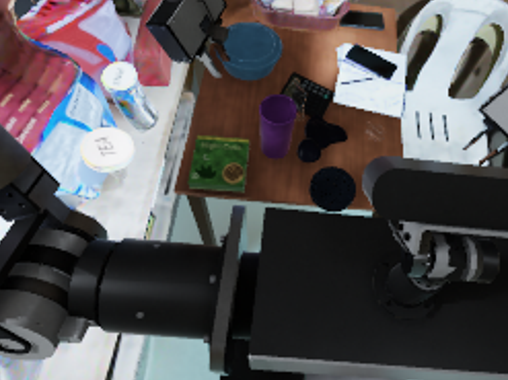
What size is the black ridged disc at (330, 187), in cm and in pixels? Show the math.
True size ~ 11.4 cm
Edges: (310, 187), (355, 187)
Size in pixels = 355 - 310 = 45 px
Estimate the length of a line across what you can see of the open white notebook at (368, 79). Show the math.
True size ~ 21.0 cm
Edges: (339, 74), (407, 86)
Size in pixels = sqrt((407 - 339)**2 + (86 - 74)**2) = 69 px
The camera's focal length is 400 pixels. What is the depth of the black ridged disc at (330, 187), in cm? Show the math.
Depth = focal length * true size / size in pixels = 400 * 11.4 / 45 = 101.3 cm
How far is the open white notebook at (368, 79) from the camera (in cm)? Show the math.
Depth = focal length * true size / size in pixels = 400 * 21.0 / 69 = 121.7 cm
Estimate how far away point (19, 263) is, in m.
0.487
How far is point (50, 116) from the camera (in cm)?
61.0
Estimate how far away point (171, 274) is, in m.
0.487
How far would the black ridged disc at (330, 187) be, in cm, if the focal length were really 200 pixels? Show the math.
Depth = focal length * true size / size in pixels = 200 * 11.4 / 45 = 50.7 cm
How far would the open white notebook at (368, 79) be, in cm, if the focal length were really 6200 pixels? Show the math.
Depth = focal length * true size / size in pixels = 6200 * 21.0 / 69 = 1887.0 cm
